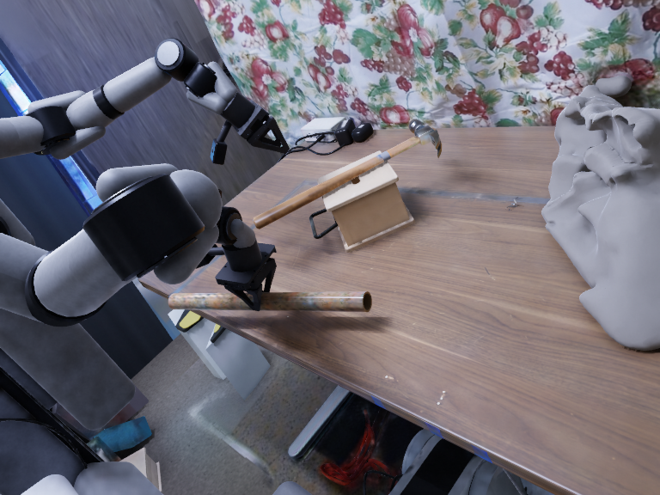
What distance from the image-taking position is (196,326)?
213.8cm

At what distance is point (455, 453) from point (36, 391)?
0.855 meters

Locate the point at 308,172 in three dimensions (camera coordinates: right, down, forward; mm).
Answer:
(-58, -209, 1451)

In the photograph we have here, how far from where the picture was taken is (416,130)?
3.549 feet

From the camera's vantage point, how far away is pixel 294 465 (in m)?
1.778

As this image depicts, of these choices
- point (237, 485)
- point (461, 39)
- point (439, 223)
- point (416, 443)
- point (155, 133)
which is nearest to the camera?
point (439, 223)

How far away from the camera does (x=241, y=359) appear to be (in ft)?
6.870

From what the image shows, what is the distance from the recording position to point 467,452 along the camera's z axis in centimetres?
116.6

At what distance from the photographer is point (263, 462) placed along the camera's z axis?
72.39 inches

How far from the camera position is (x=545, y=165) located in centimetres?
102.2

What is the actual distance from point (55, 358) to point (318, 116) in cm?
113.4

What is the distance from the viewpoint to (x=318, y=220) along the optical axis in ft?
3.973

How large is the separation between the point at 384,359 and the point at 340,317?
142 millimetres

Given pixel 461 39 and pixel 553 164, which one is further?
pixel 461 39

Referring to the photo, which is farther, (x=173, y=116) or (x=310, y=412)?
(x=173, y=116)

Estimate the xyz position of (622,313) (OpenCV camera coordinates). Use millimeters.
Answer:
(358, 80, 640)

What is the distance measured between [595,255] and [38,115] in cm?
96.9
